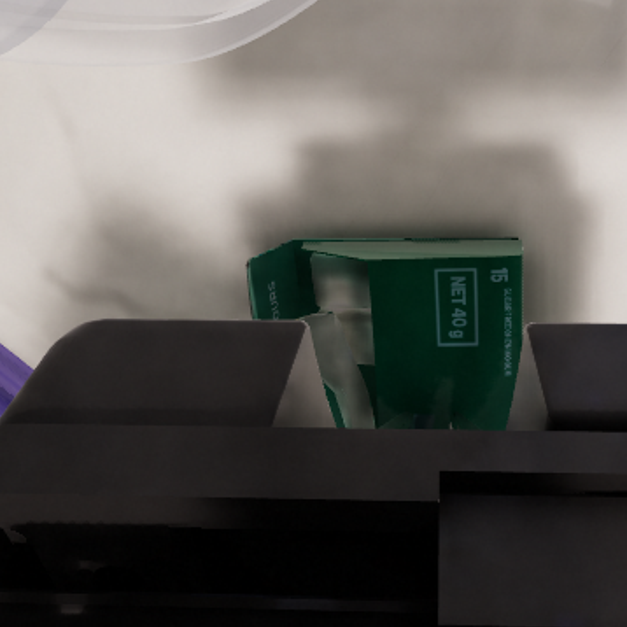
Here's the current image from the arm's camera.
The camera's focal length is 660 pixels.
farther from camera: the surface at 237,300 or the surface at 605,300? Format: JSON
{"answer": "surface at 237,300"}

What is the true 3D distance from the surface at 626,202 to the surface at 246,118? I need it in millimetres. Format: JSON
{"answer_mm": 89}

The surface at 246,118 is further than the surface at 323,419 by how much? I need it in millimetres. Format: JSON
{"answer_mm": 91}

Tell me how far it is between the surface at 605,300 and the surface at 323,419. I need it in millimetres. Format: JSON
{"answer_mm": 111}

